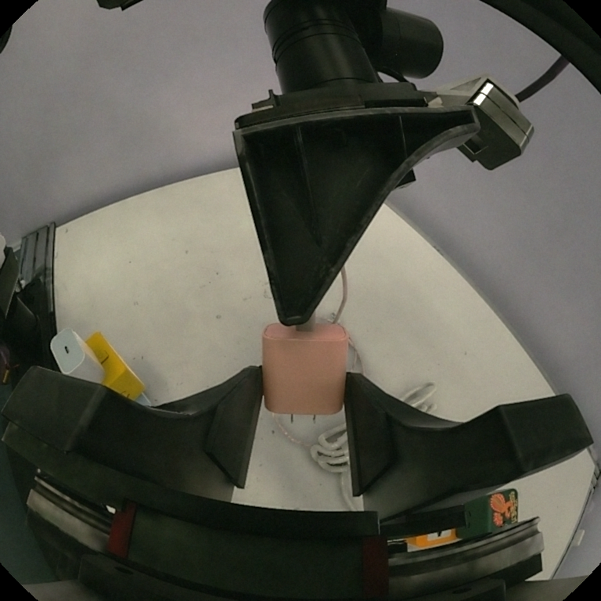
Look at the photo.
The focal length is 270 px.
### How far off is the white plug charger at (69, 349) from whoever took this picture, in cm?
about 16.8 cm

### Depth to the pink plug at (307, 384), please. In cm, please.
about 12.9 cm

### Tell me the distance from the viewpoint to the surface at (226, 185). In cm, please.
about 54.6 cm

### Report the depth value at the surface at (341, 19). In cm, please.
about 9.9 cm

